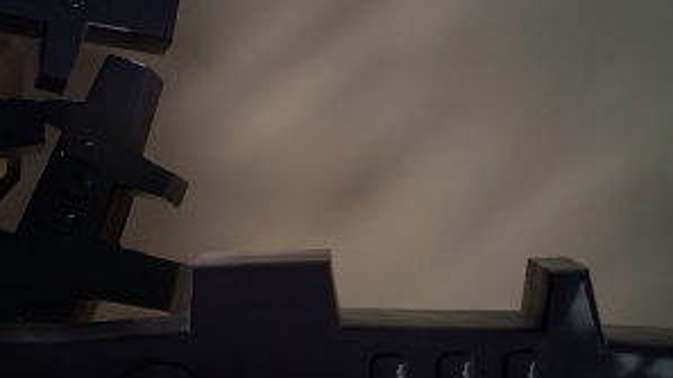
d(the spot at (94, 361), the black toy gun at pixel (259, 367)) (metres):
0.018
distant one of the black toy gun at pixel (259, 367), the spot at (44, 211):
spot at (44, 211)
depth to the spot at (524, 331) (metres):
0.097
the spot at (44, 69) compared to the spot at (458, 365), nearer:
spot at (458, 365)
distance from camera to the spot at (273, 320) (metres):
0.095
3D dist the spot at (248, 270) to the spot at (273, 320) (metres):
0.006
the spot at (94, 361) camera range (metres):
0.095
